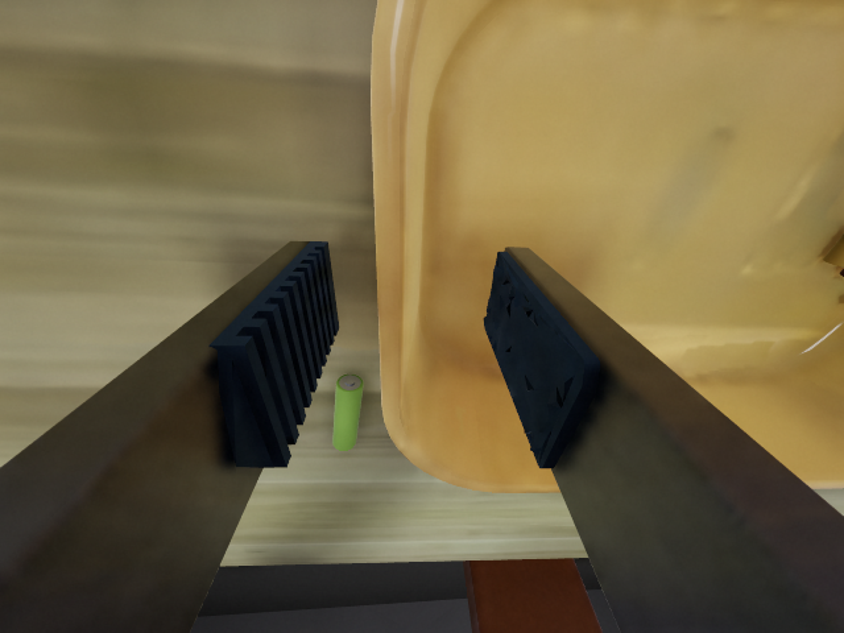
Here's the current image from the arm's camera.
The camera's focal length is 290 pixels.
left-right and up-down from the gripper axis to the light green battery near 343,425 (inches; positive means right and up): [-1.5, -4.0]
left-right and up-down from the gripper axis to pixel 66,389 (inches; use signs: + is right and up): [-7.4, -3.3]
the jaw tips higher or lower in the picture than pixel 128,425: higher
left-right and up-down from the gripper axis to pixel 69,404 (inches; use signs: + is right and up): [-7.6, -3.7]
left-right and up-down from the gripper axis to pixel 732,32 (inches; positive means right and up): [+4.0, +2.4]
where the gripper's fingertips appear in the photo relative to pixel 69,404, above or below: above
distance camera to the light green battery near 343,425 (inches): 6.3
